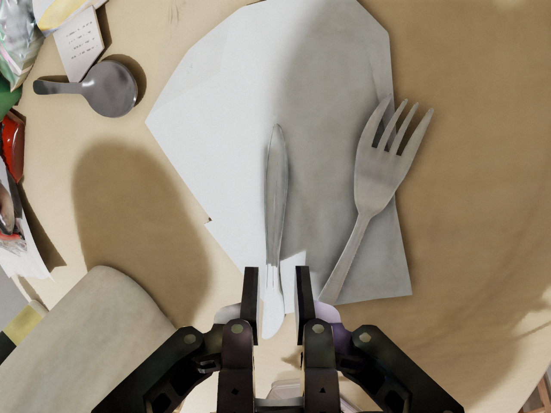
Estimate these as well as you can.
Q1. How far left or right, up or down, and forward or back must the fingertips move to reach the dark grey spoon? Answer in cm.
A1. 10.4cm to the left, 10.0cm up and 4.6cm forward in the gripper frame.

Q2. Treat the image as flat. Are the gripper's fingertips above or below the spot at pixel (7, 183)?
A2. The gripper's fingertips appear below the spot at pixel (7, 183) in the image.

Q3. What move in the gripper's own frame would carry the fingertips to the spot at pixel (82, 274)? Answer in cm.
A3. The TCP reaches the spot at pixel (82, 274) after a tool-frame translation of 22.0cm to the left, 8.8cm down and 8.2cm forward.

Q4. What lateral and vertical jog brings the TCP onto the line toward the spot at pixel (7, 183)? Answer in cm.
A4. Roughly 32.9cm to the left and 1.7cm up.

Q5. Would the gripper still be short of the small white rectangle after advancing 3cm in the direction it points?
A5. Yes.

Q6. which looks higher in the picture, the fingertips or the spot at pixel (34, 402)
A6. In the picture, the fingertips appear higher than the spot at pixel (34, 402).

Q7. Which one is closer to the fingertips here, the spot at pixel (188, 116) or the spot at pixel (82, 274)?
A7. The spot at pixel (188, 116), it's closer.

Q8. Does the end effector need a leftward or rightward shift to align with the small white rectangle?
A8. Going by the photo, left.

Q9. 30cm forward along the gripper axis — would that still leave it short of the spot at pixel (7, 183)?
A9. No.

